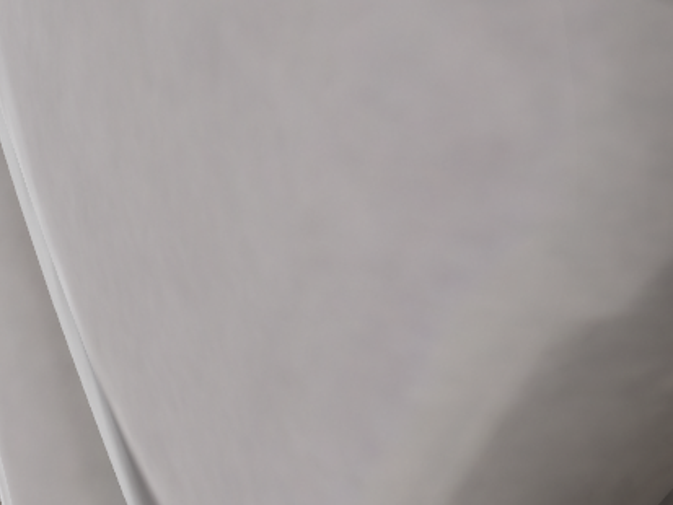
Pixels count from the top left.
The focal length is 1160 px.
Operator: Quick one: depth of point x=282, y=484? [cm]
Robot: 17.8
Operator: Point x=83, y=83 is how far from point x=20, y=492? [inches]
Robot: 6.9
